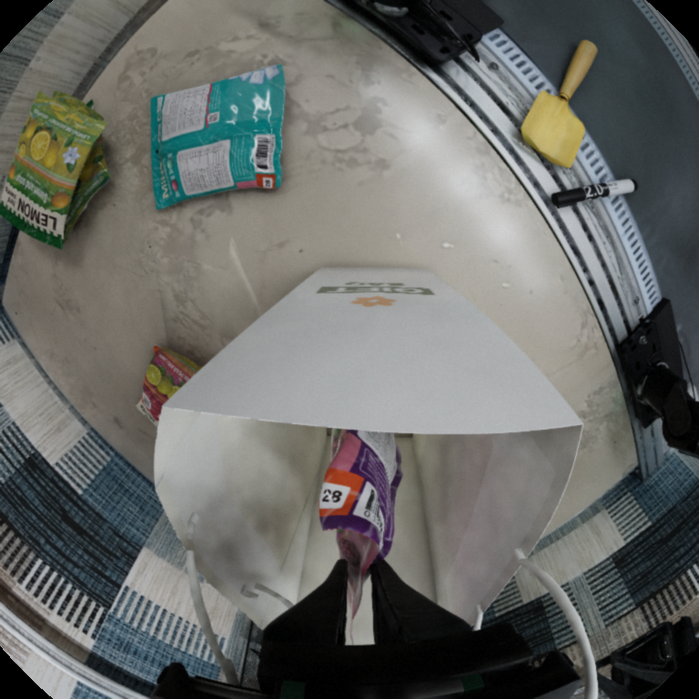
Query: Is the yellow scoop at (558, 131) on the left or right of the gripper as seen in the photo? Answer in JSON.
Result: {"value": "right"}
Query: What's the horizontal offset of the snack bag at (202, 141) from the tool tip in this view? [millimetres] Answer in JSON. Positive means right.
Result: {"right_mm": -146}
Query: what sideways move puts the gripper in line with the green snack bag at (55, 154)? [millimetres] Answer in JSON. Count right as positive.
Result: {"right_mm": -310}
